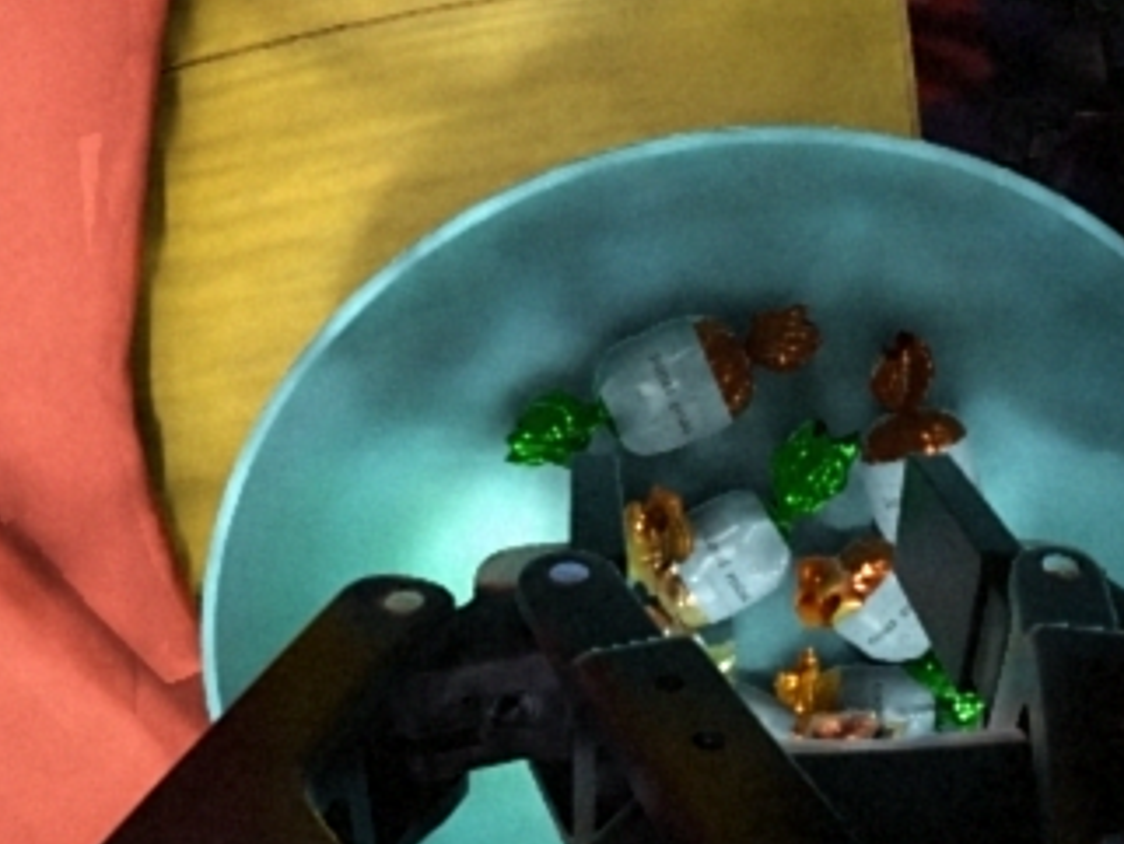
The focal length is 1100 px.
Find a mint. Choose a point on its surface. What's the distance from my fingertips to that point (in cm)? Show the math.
Where the fingertips would meet: pixel (757, 502), depth: about 17.2 cm
Mint: pixel (684, 379), depth: about 19.3 cm
Ahead = object depth - fingertip depth = 19.3 - 17.2 = 2.1 cm
Right of the fingertips: about -1.1 cm
Down from the fingertips: about -2.1 cm
Total distance = sqrt(ahead^2 + right^2 + down^2) = sqrt(2.1^2 + (-1.1)^2 + (-2.1)^2) = 3.2 cm
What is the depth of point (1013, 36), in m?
0.867
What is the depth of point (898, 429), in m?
0.200
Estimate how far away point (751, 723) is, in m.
0.090
